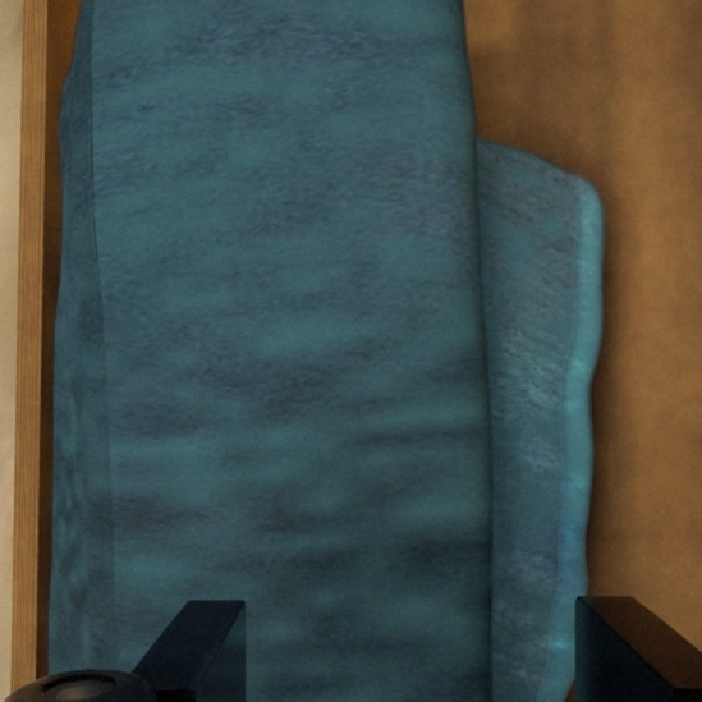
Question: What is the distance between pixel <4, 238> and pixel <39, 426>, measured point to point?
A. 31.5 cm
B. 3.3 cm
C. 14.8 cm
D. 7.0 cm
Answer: D

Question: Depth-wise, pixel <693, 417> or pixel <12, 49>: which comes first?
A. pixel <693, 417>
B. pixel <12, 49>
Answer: A

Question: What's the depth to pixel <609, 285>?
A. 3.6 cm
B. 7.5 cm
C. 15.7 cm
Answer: C

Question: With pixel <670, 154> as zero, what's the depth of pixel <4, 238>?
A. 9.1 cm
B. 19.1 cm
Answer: A

